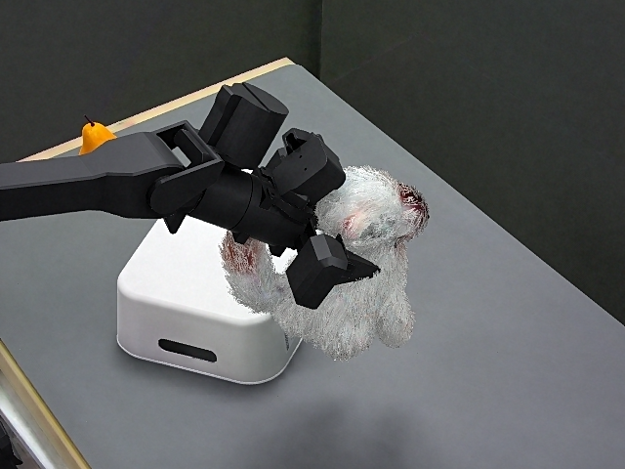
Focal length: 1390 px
Is the spot at <309, 75> farther from the camera than the white plush toy at pixel <396, 211>, or is it the other way around? Tell me briefly.

The spot at <309, 75> is more distant.

Distance of the spot at <202, 25> from the lens? Tell me briefly.

I'd estimate 307cm.

Please tell me the depth of the spot at <568, 195> as seen from the camera. Tell me briefly.

Approximately 272cm.

Estimate, in the real 3D scene, the distance from the spot at <309, 75> to the white plush toy at pixel <396, 211>. Tell me briefly.

Close to 77cm.

Check whether the spot at <607, 263> lies at a greater depth than the spot at <162, 289>.

Yes

How much is the distance from the spot at <568, 195> to the spot at <607, 263>? Tell me briefly.

I get 15cm.

distance camera the spot at <606, 265>
Tell me briefly.

Close to 271cm.

How far are the spot at <162, 289> and the spot at <533, 208> from each other? Tell me briefly.

Around 143cm, point to point.

